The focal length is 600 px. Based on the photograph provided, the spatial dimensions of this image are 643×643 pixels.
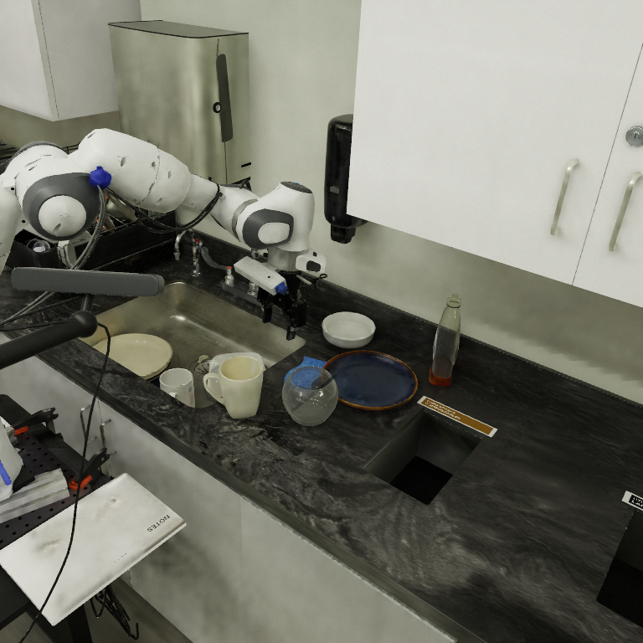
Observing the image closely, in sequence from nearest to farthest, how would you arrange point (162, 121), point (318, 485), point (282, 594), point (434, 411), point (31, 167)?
point (31, 167) → point (318, 485) → point (282, 594) → point (434, 411) → point (162, 121)

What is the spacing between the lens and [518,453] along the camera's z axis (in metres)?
1.25

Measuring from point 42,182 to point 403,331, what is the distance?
922mm

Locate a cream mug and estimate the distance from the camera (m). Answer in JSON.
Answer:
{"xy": [245, 400], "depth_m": 1.265}

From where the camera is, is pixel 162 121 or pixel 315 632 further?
pixel 162 121

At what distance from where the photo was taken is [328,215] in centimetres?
141.9

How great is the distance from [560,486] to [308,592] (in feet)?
1.74

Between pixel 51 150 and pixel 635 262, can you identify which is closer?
pixel 635 262

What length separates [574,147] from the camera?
0.82 m

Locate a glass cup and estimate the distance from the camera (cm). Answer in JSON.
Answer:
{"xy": [294, 398], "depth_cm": 124.2}

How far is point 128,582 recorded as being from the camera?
178.2 centimetres

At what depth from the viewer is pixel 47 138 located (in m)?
2.24

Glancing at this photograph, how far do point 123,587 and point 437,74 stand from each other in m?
1.75

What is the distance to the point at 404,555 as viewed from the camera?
1020 millimetres

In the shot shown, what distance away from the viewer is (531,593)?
0.97m

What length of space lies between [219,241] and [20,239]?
556 mm

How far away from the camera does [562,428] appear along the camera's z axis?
1323mm

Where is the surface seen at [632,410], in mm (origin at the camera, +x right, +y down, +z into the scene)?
(643, 184, 1250)

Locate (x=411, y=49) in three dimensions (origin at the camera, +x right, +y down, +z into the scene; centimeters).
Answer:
(13.6, -40.9, 91.2)
